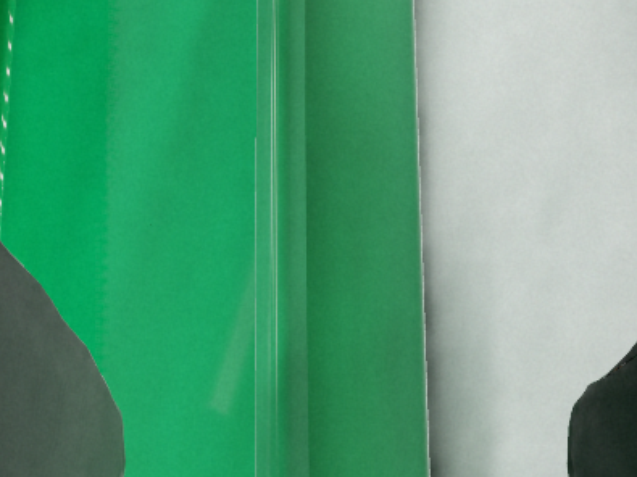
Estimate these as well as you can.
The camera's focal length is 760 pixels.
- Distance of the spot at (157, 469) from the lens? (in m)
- 0.253 meters.
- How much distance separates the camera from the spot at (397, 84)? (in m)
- 0.193 meters.
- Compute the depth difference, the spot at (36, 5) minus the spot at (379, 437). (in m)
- 0.180 meters.
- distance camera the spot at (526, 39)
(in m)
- 0.187 meters.
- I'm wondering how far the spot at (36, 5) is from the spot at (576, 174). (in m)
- 0.273 meters.
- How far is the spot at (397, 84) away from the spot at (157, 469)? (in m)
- 0.150 meters.
